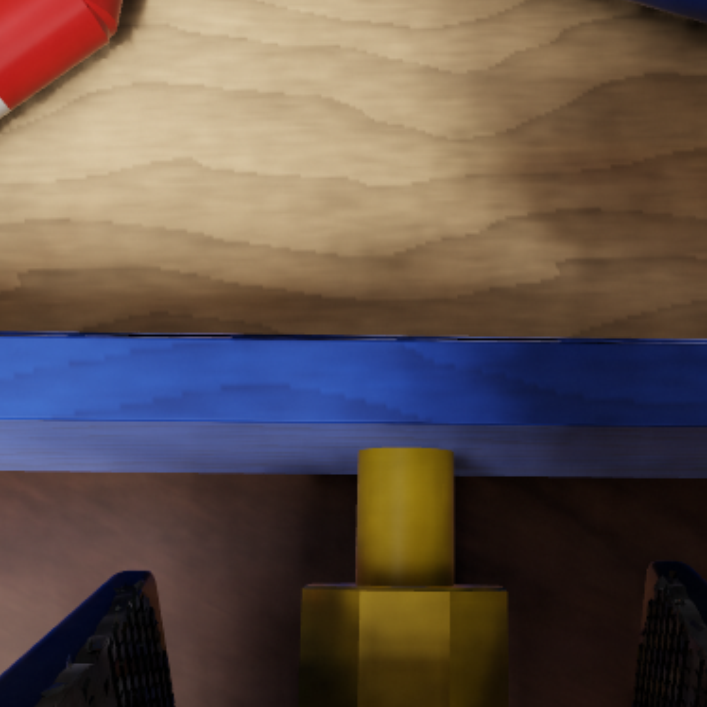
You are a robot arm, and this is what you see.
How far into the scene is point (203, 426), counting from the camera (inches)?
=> Looks like 3.4 inches.
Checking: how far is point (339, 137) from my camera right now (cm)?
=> Roughly 13.5 centimetres from the viewpoint.
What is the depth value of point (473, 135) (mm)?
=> It's roughly 134 millimetres from the lens.
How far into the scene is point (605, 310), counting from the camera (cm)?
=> Its depth is about 12.9 centimetres.
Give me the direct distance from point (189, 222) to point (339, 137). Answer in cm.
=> Approximately 2.1 centimetres.
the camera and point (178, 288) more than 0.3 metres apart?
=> No.
